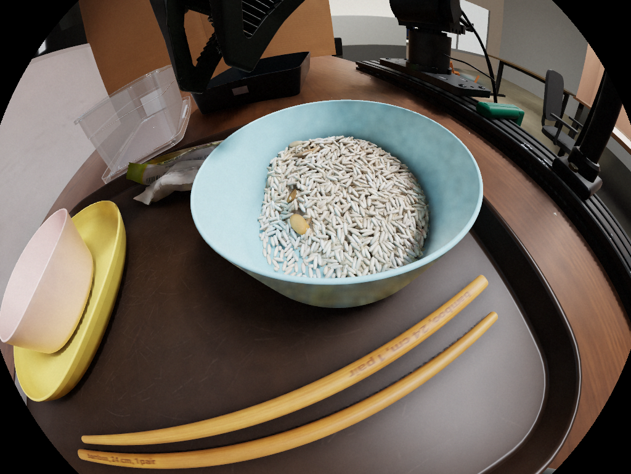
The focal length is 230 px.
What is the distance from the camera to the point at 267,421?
2.66 inches

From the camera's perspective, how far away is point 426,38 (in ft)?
0.645

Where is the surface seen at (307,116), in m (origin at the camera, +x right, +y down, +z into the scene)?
(-0.005, -0.073, 0.128)

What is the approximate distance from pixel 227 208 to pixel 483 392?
142 millimetres

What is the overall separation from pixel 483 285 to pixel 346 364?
70 mm

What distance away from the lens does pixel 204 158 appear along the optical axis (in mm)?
159

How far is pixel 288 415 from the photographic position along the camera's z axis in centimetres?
6.9

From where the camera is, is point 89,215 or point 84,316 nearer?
point 84,316

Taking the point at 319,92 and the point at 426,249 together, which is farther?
the point at 319,92

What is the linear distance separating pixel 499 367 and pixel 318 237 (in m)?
0.106

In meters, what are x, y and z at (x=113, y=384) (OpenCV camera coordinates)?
(-0.111, 0.081, 0.073)

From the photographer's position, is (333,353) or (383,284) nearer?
(383,284)

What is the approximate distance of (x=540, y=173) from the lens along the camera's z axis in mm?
133

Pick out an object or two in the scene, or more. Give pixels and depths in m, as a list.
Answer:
- clear lid (149, 154): 0.232 m
- clear plastic bin (116, 133): 0.190 m
- yellow green snack wrapper (148, 175): 0.168 m
- light blue bowl (456, 203): 0.083 m

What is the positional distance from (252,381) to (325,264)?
0.061 metres

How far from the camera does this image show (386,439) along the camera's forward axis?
0.193 feet

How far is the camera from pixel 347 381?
70 mm

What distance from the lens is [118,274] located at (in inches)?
4.12
